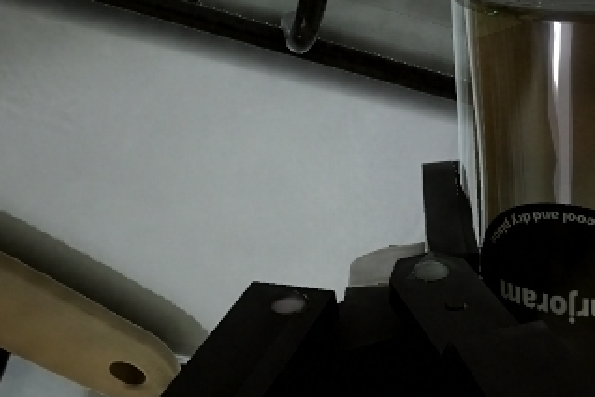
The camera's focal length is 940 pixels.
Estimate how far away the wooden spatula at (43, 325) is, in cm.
27.6
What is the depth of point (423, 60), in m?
0.272
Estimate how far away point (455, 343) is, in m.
0.101
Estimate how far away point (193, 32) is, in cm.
25.4
